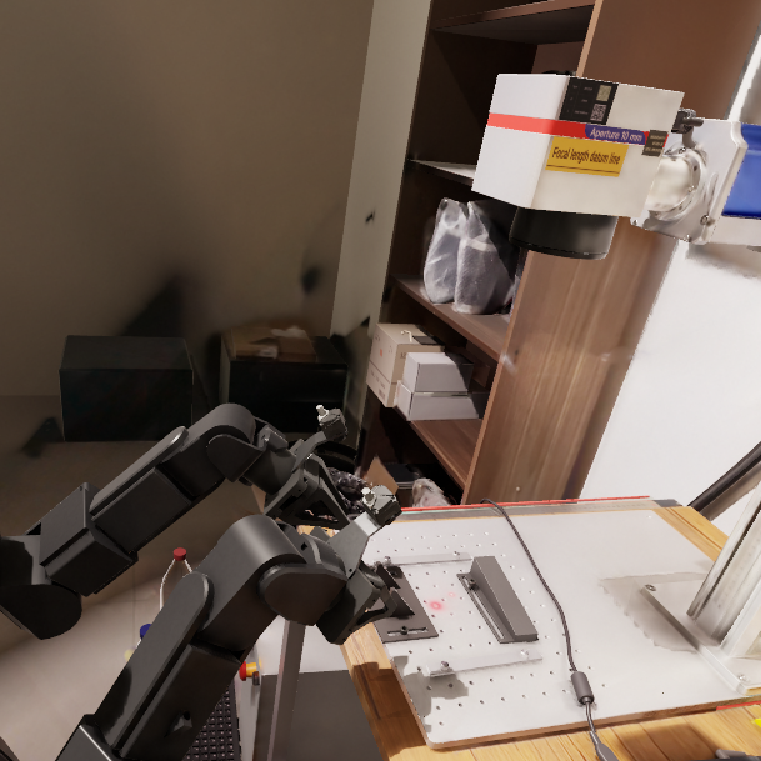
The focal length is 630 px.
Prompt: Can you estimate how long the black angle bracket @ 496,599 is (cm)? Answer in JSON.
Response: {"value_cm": 12.3}

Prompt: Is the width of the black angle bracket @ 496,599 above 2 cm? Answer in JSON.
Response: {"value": true}

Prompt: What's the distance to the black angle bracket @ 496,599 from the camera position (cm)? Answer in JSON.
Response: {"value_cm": 77.6}

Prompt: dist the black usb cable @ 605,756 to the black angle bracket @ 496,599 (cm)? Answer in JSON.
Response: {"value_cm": 20.4}

